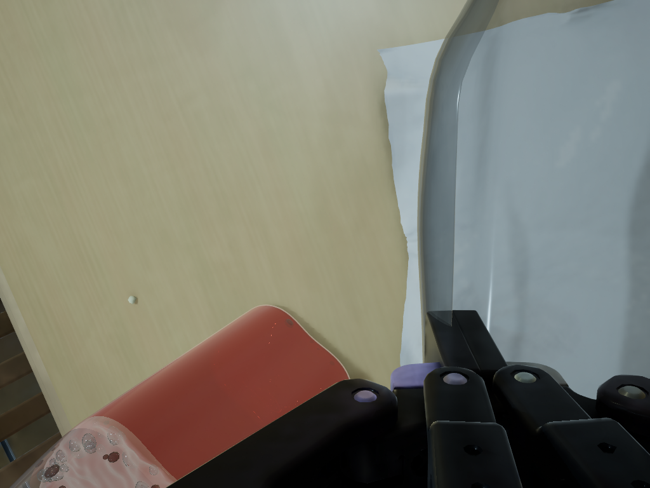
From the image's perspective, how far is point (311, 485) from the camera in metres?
0.10

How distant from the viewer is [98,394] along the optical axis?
0.43 m

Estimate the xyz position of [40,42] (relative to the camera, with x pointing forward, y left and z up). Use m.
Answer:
(0.366, 0.169, 0.120)

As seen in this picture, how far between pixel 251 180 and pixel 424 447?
0.748 ft

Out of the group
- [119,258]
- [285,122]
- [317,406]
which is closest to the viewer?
[317,406]

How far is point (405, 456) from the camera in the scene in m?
0.12

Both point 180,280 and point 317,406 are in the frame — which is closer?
point 317,406

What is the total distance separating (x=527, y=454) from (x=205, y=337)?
11.24 inches

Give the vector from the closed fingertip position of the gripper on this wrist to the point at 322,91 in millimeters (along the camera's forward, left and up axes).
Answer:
(125, 35, 99)

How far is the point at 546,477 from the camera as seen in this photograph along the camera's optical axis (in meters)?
0.10

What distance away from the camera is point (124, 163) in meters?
0.36

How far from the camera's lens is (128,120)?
1.154ft

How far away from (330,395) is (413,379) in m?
0.03

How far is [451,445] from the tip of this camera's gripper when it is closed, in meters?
0.08

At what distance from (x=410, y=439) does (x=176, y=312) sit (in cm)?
28.2

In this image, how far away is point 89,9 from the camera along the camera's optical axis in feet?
1.12

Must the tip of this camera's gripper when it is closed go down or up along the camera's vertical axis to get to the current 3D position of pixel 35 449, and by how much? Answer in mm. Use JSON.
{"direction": "down", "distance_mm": 175}

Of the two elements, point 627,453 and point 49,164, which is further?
point 49,164

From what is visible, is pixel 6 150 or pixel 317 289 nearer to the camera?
pixel 317 289

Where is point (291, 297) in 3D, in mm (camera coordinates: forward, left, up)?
(335, 18, -29)

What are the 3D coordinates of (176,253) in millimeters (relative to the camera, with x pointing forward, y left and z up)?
(363, 88, -5)

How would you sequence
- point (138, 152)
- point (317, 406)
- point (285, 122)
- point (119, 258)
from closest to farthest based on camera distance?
point (317, 406)
point (285, 122)
point (138, 152)
point (119, 258)

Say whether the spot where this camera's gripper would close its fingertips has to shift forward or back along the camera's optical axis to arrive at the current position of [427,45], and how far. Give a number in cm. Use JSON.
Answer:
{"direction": "forward", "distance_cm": 9.7}

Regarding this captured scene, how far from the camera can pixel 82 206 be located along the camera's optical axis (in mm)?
388

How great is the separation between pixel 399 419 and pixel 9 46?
367 millimetres

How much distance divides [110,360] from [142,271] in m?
0.08

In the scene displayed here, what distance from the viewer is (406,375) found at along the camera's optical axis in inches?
5.34
